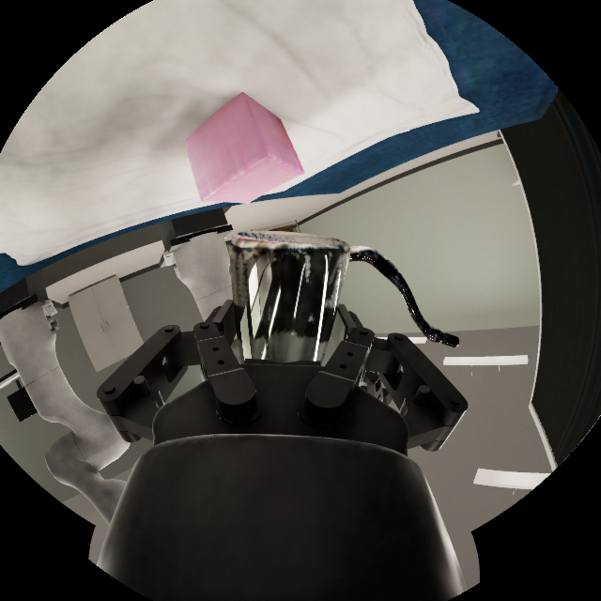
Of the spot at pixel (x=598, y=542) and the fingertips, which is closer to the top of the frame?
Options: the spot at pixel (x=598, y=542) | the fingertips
the fingertips
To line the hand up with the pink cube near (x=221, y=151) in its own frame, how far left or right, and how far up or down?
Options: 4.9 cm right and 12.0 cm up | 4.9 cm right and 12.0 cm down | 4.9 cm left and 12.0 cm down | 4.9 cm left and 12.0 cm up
4.9 cm left and 12.0 cm up
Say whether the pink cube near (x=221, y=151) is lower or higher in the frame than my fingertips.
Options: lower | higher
higher
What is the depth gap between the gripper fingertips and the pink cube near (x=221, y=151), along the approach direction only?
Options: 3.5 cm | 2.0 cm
3.5 cm
